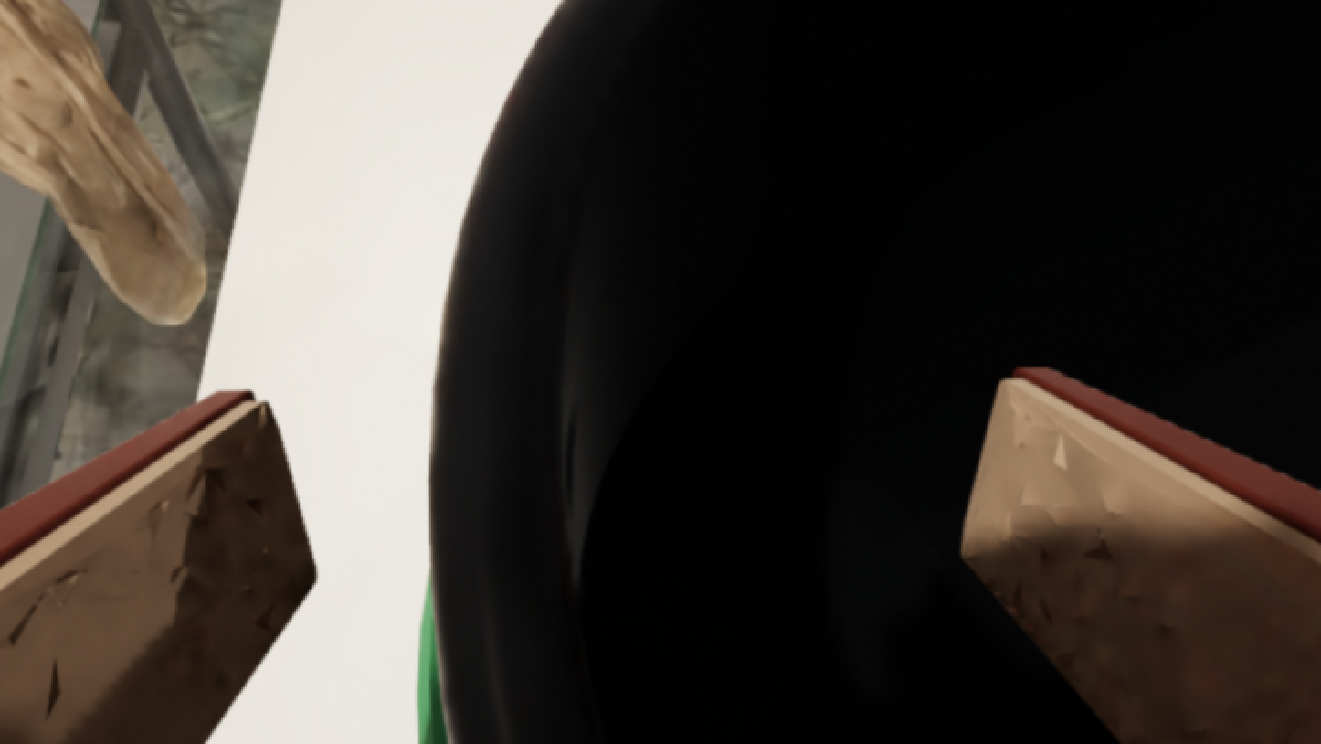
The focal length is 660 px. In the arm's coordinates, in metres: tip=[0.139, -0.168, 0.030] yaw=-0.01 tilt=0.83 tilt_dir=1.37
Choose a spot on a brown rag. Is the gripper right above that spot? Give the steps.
Brown rag: at (13, 92)
Spot straight below the gripper: (574, 585)
Error right in the image ≈ -0.258 m
Error up in the image ≈ 0.279 m
Image right, in the arm's axes = (cos(yaw), sin(yaw)) = (cos(-0.01), sin(-0.01)) = (1.000, -0.010)
Image up, in the arm's axes = (-sin(yaw), cos(yaw)) = (0.010, 1.000)
Move = error right · image right + error up · image up = -0.258 · (1.000, -0.010) + 0.279 · (0.010, 1.000) = (-0.255, 0.282) m
Target = tip + move = (0.139, -0.168) + (-0.255, 0.282) = (-0.116, 0.114) m
Length of the move = √((-0.255)² + 0.282²) = 0.380 m
Lined up (within 0.02 m)? 0.380 ≥ 0.02, so no
